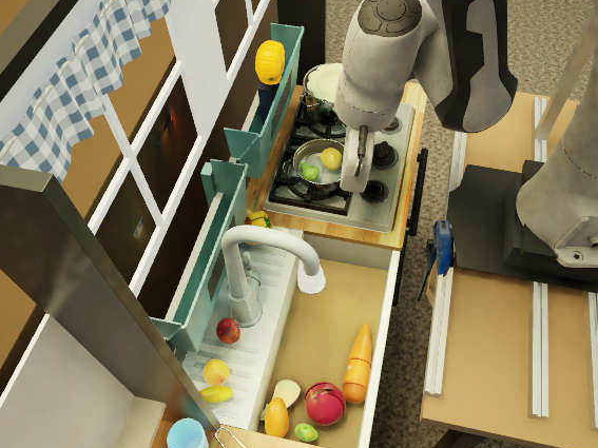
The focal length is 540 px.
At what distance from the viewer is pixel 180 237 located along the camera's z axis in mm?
1070

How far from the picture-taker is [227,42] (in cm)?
113.1

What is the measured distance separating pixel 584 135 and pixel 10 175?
0.587 m

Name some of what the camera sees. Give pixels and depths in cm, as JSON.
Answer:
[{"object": "tap spout", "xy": [239, 287], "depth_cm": 71.7}, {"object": "orange fruit", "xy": [281, 424], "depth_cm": 76.2}, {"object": "orange carrot", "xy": [360, 373], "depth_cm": 79.4}]

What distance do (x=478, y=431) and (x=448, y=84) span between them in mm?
453

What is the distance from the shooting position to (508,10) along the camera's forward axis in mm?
2049

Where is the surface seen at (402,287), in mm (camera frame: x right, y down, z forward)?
(275, 168, 1411)

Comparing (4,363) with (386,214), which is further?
(386,214)

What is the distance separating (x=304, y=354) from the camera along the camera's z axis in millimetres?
855

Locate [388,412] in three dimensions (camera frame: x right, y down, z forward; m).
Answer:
(0.209, 0.439, 1.234)

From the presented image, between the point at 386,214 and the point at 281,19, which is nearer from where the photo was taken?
the point at 386,214

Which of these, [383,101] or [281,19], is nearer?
[383,101]

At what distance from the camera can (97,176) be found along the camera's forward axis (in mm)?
735

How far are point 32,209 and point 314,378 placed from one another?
61.9 centimetres

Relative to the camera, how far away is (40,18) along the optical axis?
13.81 inches

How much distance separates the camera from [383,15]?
0.590 metres

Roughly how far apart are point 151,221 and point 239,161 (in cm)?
19.8

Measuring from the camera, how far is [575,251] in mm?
726
